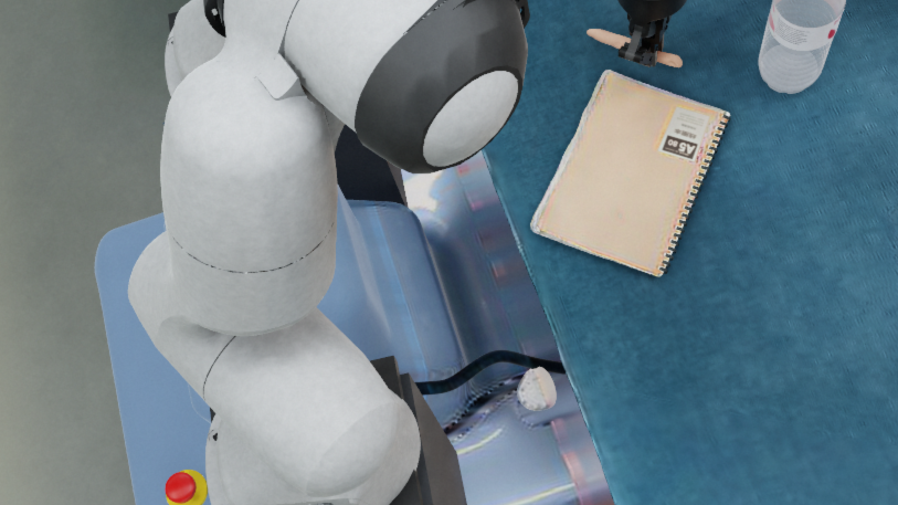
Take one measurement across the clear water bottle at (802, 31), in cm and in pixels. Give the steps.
Actual size ≈ 6.7 cm
Endpoints: (767, 20), (831, 41)
Apparent size = √((831 - 767)² + (41 - 20)²) = 67 px
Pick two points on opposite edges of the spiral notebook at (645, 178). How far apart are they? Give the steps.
Actual size ≈ 15.1 cm
Endpoints: (567, 146), (694, 198)
Apparent size = √((694 - 567)² + (198 - 146)²) = 137 px
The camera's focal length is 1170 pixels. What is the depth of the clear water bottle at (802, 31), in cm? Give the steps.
Depth = focal length × actual size / apparent size = 1170 × 6.7 / 67 = 117.0 cm
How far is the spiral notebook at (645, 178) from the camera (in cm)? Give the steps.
Depth = focal length × actual size / apparent size = 1170 × 15.1 / 137 = 129.0 cm
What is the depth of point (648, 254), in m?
1.24
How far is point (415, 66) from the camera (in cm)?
60.3
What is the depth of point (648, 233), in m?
1.25
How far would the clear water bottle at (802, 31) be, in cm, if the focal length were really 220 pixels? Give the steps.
Depth = focal length × actual size / apparent size = 220 × 6.7 / 67 = 22.0 cm
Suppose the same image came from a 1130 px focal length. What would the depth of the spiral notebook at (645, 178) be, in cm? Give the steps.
Depth = focal length × actual size / apparent size = 1130 × 15.1 / 137 = 124.5 cm
